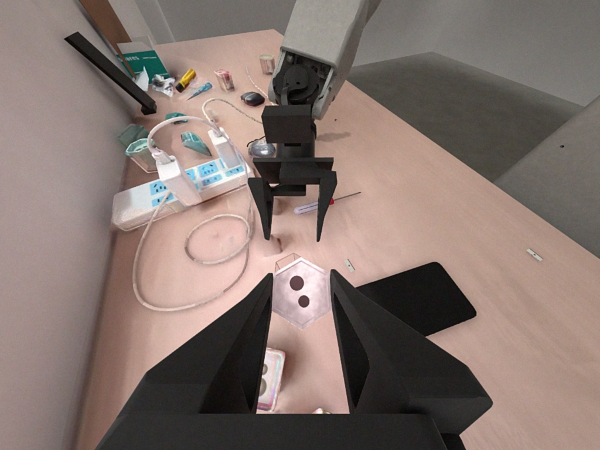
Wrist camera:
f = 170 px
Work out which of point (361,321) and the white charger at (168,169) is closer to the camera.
point (361,321)

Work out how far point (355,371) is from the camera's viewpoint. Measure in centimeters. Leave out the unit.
8.2

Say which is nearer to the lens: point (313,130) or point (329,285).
point (329,285)

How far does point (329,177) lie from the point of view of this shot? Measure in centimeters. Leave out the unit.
21.1

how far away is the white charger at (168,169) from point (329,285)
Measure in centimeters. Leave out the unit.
26.7

